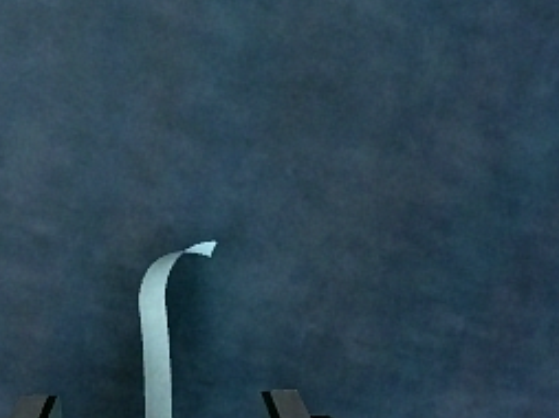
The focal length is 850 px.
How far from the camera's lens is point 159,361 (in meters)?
0.164

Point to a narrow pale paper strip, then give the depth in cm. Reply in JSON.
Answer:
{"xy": [150, 287], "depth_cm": 16.6}

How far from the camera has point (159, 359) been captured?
0.538ft

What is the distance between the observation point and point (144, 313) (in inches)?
6.72

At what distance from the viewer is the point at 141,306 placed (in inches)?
6.75
